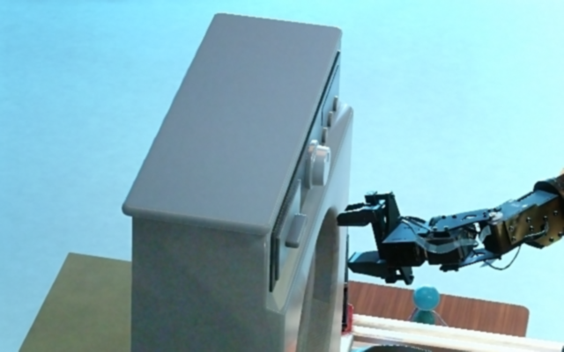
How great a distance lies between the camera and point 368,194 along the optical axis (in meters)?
2.027

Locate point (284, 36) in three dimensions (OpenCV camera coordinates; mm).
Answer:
(2, -148, 2129)

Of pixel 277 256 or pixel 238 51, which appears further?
pixel 238 51

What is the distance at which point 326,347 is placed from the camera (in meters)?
2.273

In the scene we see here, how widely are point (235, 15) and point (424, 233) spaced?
35.0 cm

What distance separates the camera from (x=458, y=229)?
77.96 inches

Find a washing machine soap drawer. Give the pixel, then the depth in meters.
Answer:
(286,231), 1.911 meters

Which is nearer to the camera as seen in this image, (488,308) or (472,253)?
(472,253)

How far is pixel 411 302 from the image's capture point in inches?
100.25

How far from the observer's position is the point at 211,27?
7.023 ft

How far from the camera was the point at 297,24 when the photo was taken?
215.1 cm

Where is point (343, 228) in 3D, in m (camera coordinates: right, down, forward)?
(0.069, 0.059, 2.255)

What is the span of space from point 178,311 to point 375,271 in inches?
9.28

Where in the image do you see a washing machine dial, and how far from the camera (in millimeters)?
(319, 157), 2006 millimeters

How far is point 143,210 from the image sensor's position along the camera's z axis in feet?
6.095

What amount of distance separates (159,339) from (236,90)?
0.895 ft

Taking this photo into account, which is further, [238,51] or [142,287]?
[238,51]

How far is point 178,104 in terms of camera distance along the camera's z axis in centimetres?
201.1

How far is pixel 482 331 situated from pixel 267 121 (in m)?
0.627
